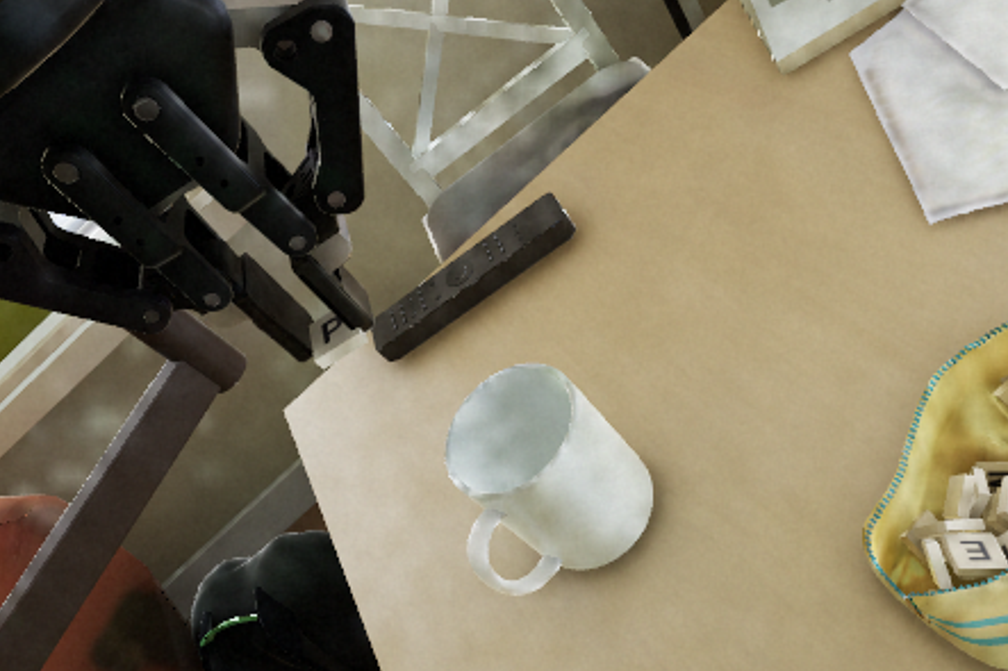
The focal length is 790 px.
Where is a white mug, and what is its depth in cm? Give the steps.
Pixel: (501, 435)
Opposite edges: (503, 368), (578, 568)
Size in the image = √((578 − 503)² + (568 − 368)²) = 214 px
Real size ≈ 11.8 cm
Depth = focal length × real size ÷ size in the image = 790 × 11.8 ÷ 214 = 43.6 cm
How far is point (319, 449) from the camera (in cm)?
66.6
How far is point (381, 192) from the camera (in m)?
1.525
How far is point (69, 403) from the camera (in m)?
1.498
